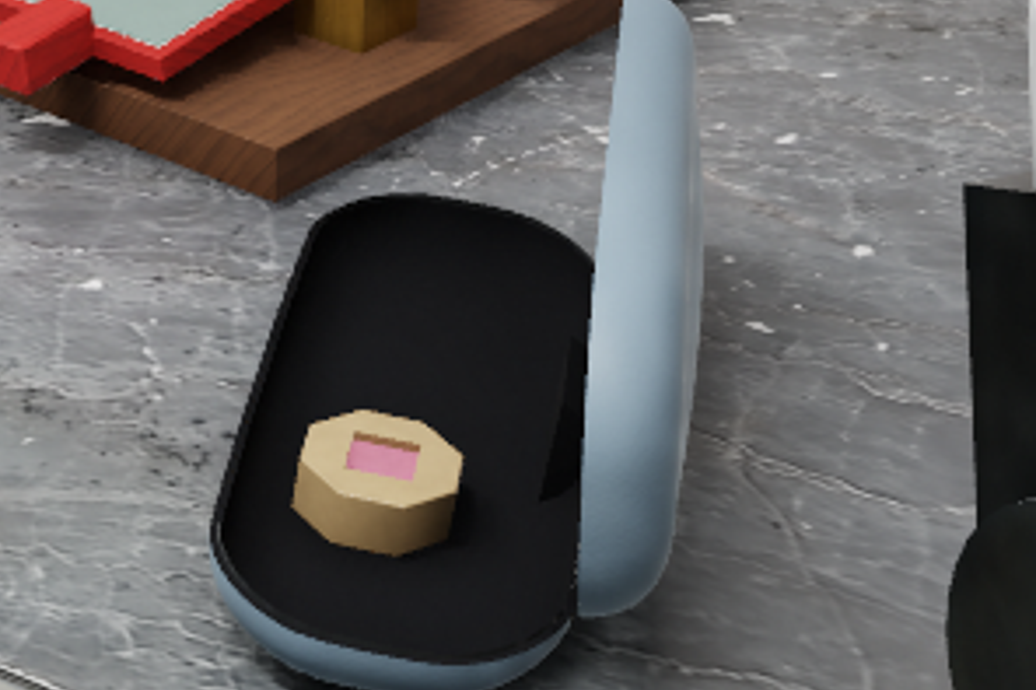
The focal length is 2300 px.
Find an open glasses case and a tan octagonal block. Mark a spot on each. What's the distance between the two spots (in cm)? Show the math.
Open glasses case: pixel (575, 418), depth ≈ 43.6 cm
Tan octagonal block: pixel (414, 471), depth ≈ 43.5 cm
Gap across the image ≈ 3.2 cm
Depth gap = 43.6 − 43.5 = 0.1 cm
Distance = √(gap across the image² + depth gap²) = √(3.2² + 0.1²) = 3.2 cm
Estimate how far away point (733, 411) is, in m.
0.482
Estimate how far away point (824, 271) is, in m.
0.534
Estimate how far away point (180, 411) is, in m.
0.480
